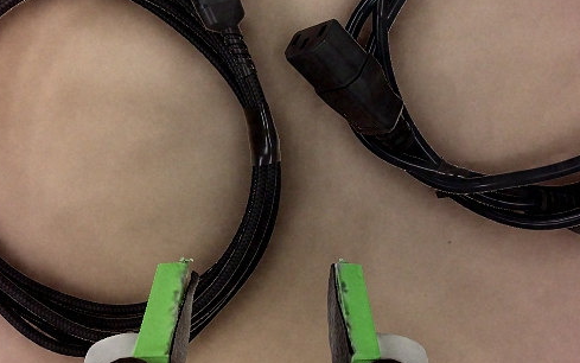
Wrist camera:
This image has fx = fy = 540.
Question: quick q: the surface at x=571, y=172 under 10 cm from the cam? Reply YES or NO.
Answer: NO

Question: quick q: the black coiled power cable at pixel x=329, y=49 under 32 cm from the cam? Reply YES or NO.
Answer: YES

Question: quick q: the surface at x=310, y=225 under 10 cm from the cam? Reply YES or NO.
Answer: NO

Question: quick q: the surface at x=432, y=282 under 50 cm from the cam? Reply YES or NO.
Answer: YES

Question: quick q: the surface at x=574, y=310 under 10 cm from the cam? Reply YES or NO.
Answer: NO

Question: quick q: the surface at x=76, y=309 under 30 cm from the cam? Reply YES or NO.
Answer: YES

